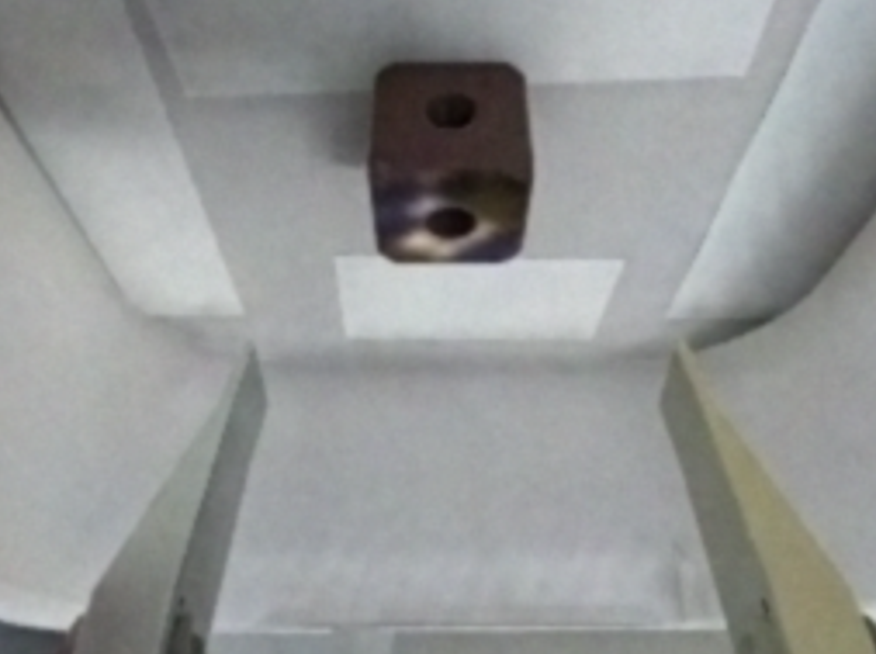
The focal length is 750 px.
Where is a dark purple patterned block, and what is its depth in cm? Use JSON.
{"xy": [455, 150], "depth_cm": 15.7}
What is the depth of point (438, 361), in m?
0.302
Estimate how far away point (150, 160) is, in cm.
20.2
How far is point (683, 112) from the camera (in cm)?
18.9
